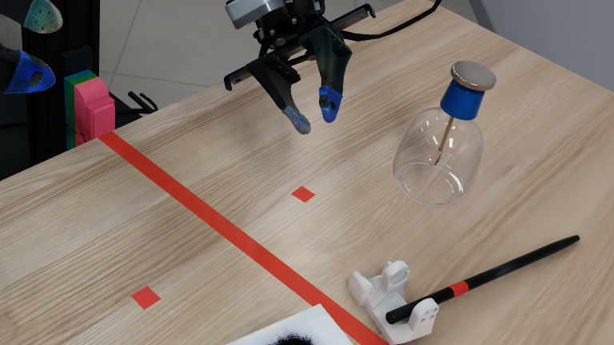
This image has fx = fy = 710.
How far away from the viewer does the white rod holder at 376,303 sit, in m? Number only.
0.643
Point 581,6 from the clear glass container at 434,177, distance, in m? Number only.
1.528
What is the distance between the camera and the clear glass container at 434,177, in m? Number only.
0.748
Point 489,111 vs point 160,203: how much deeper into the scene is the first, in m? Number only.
0.251
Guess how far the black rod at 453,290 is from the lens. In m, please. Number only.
0.653
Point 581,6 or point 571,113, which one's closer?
point 571,113
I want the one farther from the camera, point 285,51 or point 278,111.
point 278,111
